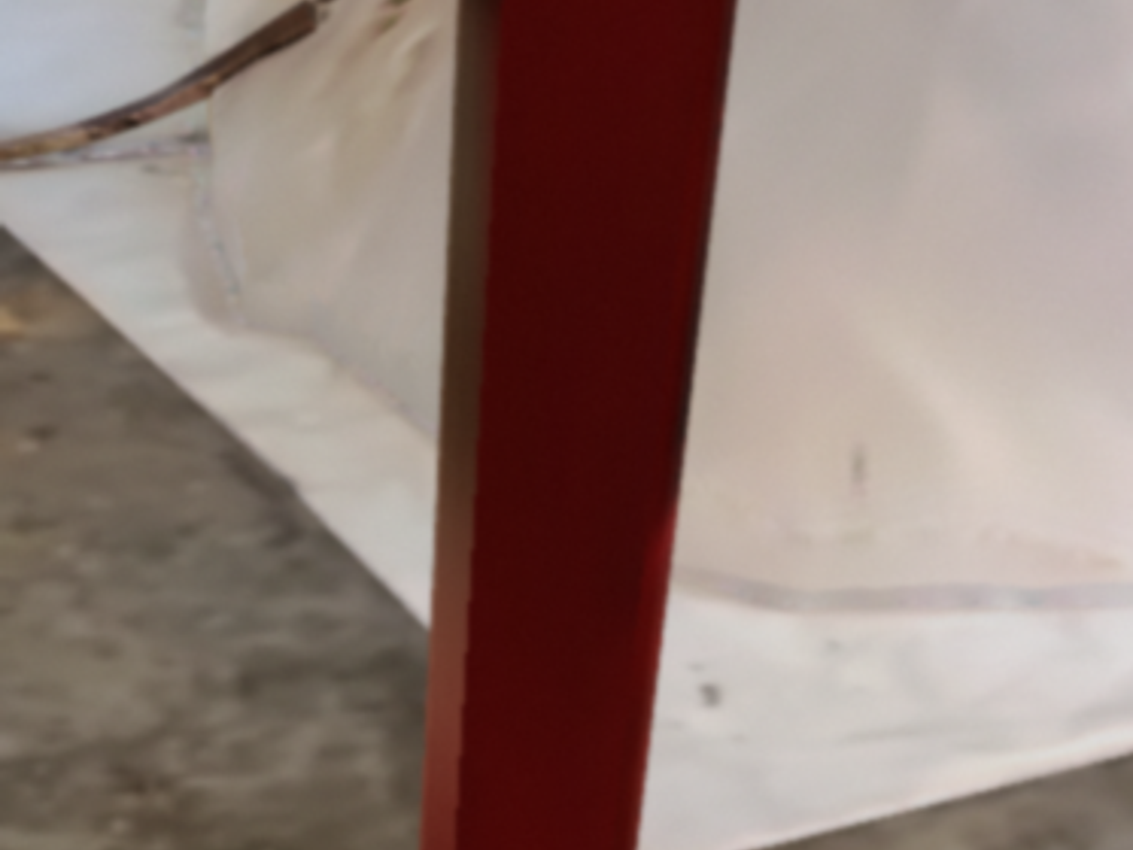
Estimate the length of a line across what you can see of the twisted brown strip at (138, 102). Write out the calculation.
Real span ≈ 6.3 cm
Endpoints: (23, 157), (315, 20)
Span in the image = √((315 − 23)² + (157 − 20)²) = 323 px
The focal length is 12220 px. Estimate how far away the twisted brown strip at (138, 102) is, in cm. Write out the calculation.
Depth = focal length × real span / span in the image = 12220 × 6.3 / 323 = 238.3 cm
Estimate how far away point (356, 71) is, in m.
2.30
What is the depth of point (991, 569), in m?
2.19
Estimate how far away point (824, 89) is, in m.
2.21
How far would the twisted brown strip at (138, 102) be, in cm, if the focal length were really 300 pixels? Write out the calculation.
Depth = focal length × real span / span in the image = 300 × 6.3 / 323 = 5.9 cm
